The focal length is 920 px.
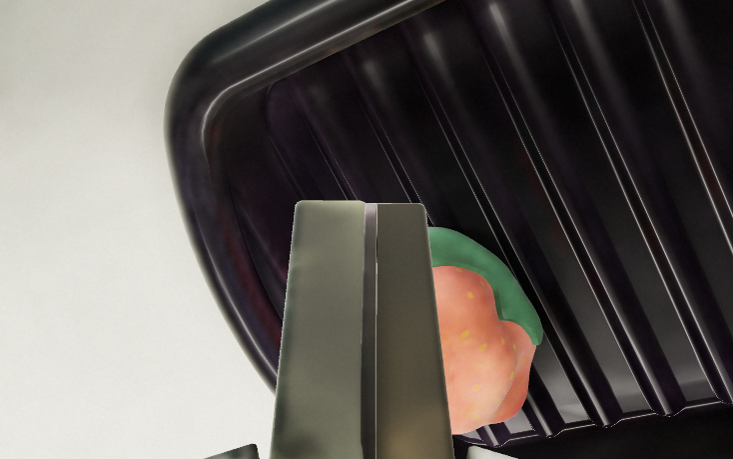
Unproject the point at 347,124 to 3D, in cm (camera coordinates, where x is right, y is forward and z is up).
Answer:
(-0.5, 23.5, 2.7)

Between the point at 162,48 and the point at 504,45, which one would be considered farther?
the point at 162,48

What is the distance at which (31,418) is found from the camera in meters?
0.356

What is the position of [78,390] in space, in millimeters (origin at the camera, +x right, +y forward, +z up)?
(-104, 336, -58)

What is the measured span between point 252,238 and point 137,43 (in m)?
0.064

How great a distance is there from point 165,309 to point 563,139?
0.146m

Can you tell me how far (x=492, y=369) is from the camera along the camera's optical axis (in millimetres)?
206

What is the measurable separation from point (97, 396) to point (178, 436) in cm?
3.4

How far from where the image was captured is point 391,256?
7.4cm

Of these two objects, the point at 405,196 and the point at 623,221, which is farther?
the point at 405,196

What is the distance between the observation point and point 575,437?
0.250m

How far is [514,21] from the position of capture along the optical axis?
20.6cm

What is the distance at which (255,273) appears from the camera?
0.787 feet

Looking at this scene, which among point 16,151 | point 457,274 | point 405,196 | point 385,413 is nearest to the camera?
point 385,413

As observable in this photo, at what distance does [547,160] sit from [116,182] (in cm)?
13.4

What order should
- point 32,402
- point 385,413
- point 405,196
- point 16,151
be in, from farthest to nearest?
point 32,402
point 16,151
point 405,196
point 385,413

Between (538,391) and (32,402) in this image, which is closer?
(538,391)

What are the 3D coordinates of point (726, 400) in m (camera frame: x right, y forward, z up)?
(0.090, 0.229, -0.043)

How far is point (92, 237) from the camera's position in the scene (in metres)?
0.295

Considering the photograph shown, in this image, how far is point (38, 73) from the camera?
271 millimetres

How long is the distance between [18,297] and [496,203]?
0.603ft

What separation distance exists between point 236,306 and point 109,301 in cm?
8.4

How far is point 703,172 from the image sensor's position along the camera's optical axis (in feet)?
0.671
